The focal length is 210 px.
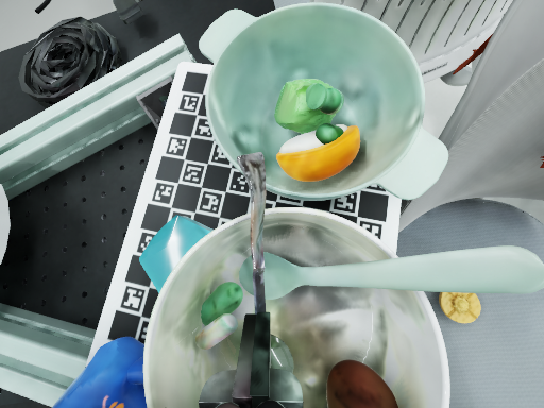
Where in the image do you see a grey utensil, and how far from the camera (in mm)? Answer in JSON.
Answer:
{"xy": [250, 168], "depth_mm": 80}

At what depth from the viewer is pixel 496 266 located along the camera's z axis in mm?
67

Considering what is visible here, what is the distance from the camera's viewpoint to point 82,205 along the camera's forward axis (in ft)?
0.77

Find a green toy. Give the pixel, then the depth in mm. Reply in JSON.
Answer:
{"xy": [296, 97], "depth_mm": 126}

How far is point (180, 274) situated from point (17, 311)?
257mm

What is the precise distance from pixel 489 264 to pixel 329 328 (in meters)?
0.10

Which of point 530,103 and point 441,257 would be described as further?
point 530,103

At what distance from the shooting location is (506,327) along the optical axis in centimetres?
41.9

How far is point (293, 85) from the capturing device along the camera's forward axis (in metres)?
0.13

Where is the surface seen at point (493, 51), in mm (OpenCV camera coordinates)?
(108, -75, 102)

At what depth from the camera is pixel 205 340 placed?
0.12 meters

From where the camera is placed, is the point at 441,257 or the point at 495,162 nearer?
the point at 441,257

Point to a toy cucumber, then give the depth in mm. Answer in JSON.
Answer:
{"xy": [209, 315], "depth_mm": 132}

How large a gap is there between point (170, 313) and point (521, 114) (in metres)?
0.26

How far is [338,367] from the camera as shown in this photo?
0.417ft

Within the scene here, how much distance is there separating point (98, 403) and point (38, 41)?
1.391 ft

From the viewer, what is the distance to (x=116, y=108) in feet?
0.67

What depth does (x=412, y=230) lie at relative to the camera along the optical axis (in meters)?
0.48

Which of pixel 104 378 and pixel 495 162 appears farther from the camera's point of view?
pixel 495 162

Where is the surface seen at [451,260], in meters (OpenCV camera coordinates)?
(0.063, 0.020, 0.074)

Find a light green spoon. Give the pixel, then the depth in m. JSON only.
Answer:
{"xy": [516, 279], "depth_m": 0.064}
